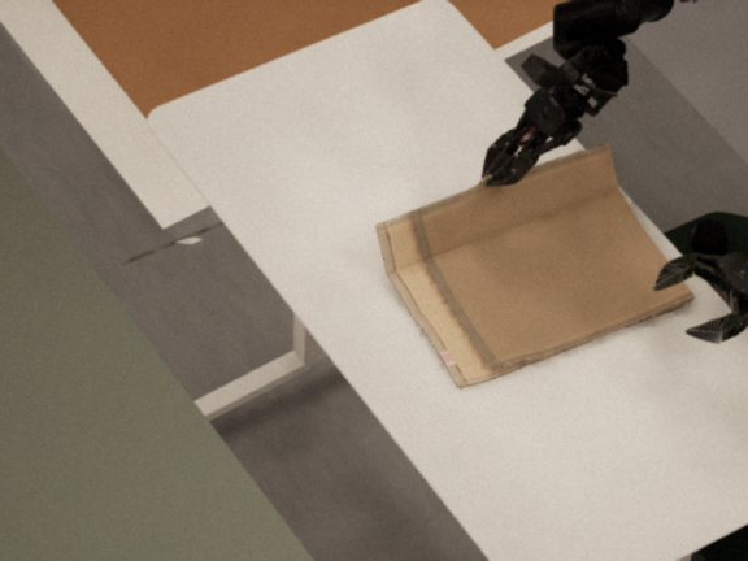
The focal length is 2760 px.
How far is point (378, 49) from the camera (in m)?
4.707
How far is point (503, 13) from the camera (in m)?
5.907
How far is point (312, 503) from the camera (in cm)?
504.4
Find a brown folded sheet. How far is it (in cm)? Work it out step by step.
Position in the image: (466, 266)
Edge pixels: (407, 309), (638, 220)
Size in pixels = √((638 − 407)² + (309 − 220)²) = 248 px
Physical size ≈ 41.4 cm
Depth = focal length × physical size ÷ size in pixels = 2760 × 41.4 ÷ 248 = 460.7 cm
